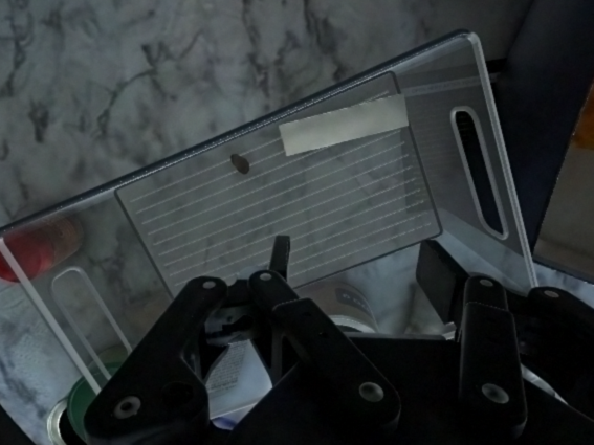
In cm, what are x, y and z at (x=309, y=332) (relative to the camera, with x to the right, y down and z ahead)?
(0.3, 2.7, 8.8)

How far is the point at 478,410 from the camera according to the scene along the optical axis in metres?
0.070

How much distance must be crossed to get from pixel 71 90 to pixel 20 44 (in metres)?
0.048

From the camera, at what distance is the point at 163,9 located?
9.98 inches

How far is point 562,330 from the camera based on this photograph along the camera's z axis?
115mm

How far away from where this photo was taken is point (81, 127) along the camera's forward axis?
27.9cm

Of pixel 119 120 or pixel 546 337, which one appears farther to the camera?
pixel 119 120

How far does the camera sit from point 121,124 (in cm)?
27.8

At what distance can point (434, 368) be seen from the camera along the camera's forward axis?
8.7 centimetres

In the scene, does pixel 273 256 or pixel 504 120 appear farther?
pixel 504 120

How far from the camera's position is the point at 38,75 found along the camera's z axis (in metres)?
0.267

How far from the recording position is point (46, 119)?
0.277 m

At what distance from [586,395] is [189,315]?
11.5 cm

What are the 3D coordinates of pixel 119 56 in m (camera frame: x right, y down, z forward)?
(-0.137, -0.129, 0.263)

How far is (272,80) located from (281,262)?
0.604ft

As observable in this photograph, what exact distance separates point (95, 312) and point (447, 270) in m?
0.322

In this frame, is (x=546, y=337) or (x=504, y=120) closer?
(x=546, y=337)

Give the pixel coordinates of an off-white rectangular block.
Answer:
[388,117]
